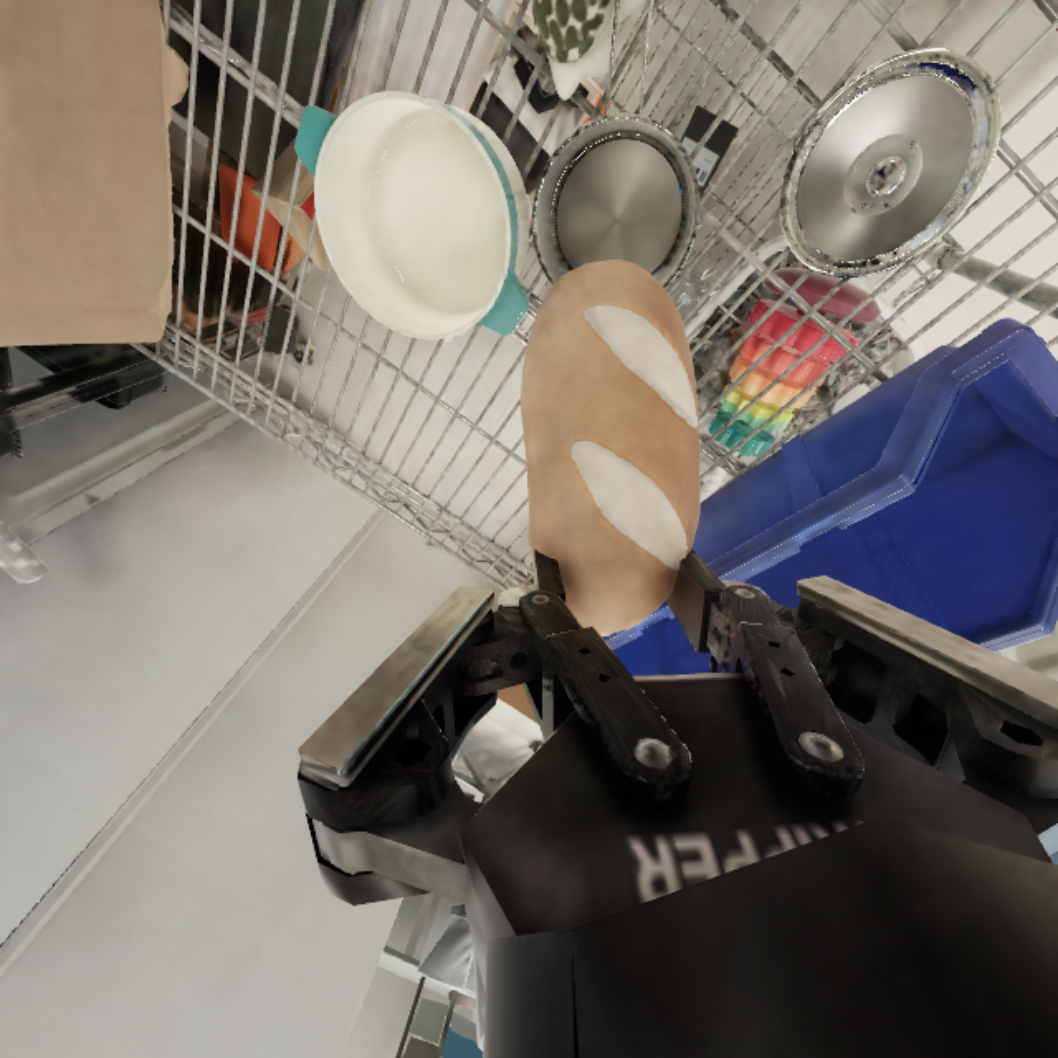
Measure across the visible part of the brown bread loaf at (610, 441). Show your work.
True size ≈ 12.7 cm
Edge pixels: (599, 261), (623, 629)
Apparent size = √((623 − 599)² + (629 − 261)²) = 369 px
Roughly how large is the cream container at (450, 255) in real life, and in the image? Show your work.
True size ≈ 13.2 cm
Edge pixels: (317, 219), (528, 208)
Apparent size = √((528 − 317)² + (219 − 208)²) = 211 px
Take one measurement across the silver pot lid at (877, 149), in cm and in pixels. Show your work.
True size ≈ 9.7 cm
Edge pixels: (828, 100), (952, 224)
Apparent size = √((952 − 828)² + (224 − 100)²) = 175 px
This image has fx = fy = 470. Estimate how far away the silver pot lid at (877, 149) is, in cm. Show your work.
Depth = focal length × true size ÷ apparent size = 470 × 9.7 ÷ 175 = 26.1 cm
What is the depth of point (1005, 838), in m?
0.065
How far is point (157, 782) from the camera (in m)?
0.754
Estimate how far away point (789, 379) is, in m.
0.678
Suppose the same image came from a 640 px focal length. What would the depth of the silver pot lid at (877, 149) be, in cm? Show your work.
Depth = focal length × true size ÷ apparent size = 640 × 9.7 ÷ 175 = 35.5 cm
